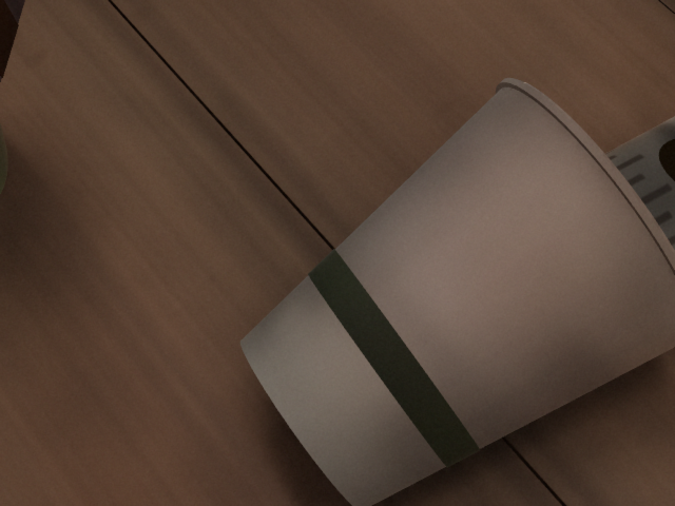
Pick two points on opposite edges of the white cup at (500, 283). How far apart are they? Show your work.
Real size ≈ 10.8 cm
Endpoints: (300, 443), (627, 182)
Size in pixels = √((627 - 300)² + (443 - 182)²) = 418 px
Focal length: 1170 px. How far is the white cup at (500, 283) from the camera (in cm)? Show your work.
Distance from the camera = focal length × real size / size in pixels = 1170 × 10.8 / 418 = 30.2 cm
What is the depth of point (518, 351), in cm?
30.4
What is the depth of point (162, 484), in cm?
36.6
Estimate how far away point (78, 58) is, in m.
0.431
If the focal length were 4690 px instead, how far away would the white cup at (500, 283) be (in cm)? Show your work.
Distance from the camera = focal length × real size / size in pixels = 4690 × 10.8 / 418 = 121.2 cm
